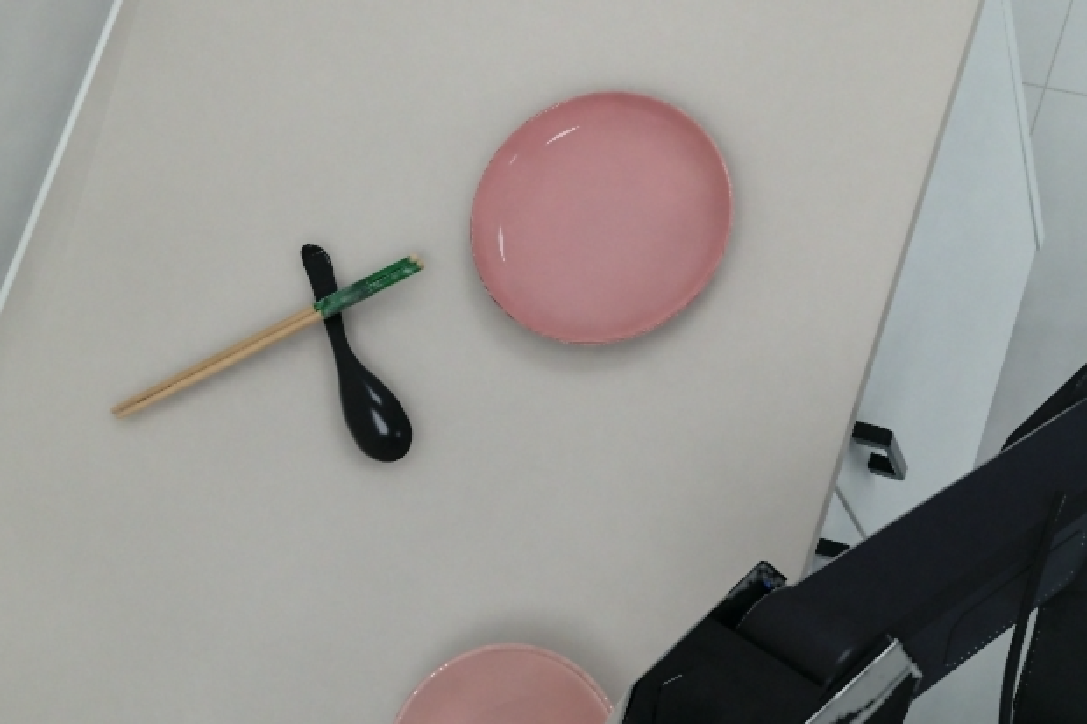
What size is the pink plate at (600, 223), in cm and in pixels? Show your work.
Real size ≈ 17.1 cm
Opposite edges: (506, 312), (696, 122)
Size in pixels = √((696 - 506)² + (312 - 122)²) = 269 px
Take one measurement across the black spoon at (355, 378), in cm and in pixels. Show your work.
Real size ≈ 10.6 cm
Opposite edges: (325, 319), (396, 460)
Size in pixels = √((396 - 325)² + (460 - 319)²) = 158 px
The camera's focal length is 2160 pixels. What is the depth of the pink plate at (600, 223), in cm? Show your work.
Distance = focal length · real size / size in pixels = 2160 · 17.1 / 269 = 137.3 cm
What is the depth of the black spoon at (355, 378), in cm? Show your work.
Distance = focal length · real size / size in pixels = 2160 · 10.6 / 158 = 144.9 cm
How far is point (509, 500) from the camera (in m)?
1.36
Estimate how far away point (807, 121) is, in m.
1.37
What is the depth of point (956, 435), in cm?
182.8
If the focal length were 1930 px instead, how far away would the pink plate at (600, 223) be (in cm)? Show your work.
Distance = focal length · real size / size in pixels = 1930 · 17.1 / 269 = 122.7 cm
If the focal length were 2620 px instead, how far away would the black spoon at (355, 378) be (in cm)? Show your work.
Distance = focal length · real size / size in pixels = 2620 · 10.6 / 158 = 175.8 cm
